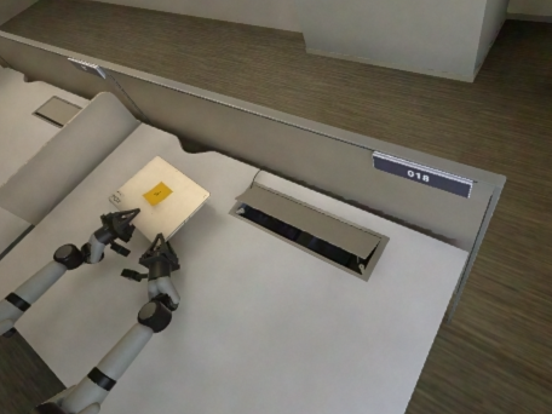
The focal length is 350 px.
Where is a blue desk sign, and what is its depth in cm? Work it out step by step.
Location: (424, 174)
Edges: (372, 158), (470, 189)
Size in pixels = √((470 - 372)² + (189 - 158)²) = 103 px
Actual size ≈ 21.9 cm
Depth = focal length × actual size / size in pixels = 350 × 21.9 / 103 = 74.4 cm
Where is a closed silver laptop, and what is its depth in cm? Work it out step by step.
Location: (157, 214)
Edges: (133, 224), (183, 173)
Size in pixels = √((183 - 133)² + (224 - 173)²) = 71 px
Actual size ≈ 21.8 cm
Depth = focal length × actual size / size in pixels = 350 × 21.8 / 71 = 107.5 cm
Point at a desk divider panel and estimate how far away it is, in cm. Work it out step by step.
Location: (29, 188)
Edges: (48, 141), (83, 179)
Size in pixels = √((83 - 48)² + (179 - 141)²) = 52 px
Actual size ≈ 18.9 cm
Depth = focal length × actual size / size in pixels = 350 × 18.9 / 52 = 127.2 cm
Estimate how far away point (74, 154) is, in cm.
132.2
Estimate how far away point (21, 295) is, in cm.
94.4
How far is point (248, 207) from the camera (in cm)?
121.2
